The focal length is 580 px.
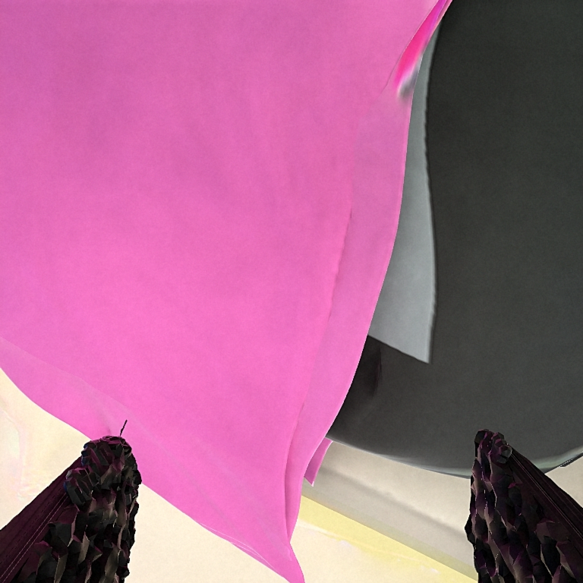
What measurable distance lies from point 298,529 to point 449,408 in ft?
0.519

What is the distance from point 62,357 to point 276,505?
0.089 metres

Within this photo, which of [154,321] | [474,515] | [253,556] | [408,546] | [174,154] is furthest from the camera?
[408,546]

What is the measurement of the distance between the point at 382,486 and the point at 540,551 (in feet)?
0.654

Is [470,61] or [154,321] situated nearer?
[470,61]

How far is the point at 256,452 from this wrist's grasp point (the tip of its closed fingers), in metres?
0.088

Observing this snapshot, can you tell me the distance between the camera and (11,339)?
0.208 meters

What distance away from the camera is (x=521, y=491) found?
76 mm

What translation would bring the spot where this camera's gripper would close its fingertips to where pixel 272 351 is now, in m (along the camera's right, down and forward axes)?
(-0.007, -0.012, 0.062)

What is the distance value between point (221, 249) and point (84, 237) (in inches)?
1.71

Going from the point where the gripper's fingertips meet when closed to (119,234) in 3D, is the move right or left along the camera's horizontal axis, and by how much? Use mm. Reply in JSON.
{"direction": "left", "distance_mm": 49}

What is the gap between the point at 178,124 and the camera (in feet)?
0.435

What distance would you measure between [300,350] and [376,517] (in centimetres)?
15.4

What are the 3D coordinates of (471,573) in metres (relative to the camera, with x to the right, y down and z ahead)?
(0.085, 0.133, 0.272)

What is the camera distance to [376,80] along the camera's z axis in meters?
0.117

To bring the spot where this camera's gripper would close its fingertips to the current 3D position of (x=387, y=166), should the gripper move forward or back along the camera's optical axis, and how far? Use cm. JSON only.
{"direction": "forward", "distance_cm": 2.9}

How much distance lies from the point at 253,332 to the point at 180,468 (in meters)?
0.085

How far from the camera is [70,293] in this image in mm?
175

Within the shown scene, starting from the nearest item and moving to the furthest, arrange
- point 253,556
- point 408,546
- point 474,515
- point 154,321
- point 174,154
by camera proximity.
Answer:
point 474,515 → point 174,154 → point 154,321 → point 253,556 → point 408,546

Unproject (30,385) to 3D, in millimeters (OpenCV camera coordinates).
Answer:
(-102, 37, 226)

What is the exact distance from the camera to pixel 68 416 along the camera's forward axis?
0.231m

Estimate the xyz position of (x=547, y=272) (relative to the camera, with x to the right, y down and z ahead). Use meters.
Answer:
(0.066, -0.005, 0.150)

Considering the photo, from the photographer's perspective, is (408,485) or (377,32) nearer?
(377,32)

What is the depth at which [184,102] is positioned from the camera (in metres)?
0.129

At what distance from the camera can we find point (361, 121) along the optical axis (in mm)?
123

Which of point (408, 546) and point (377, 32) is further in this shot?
point (408, 546)

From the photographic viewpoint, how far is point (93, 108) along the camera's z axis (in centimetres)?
14.1
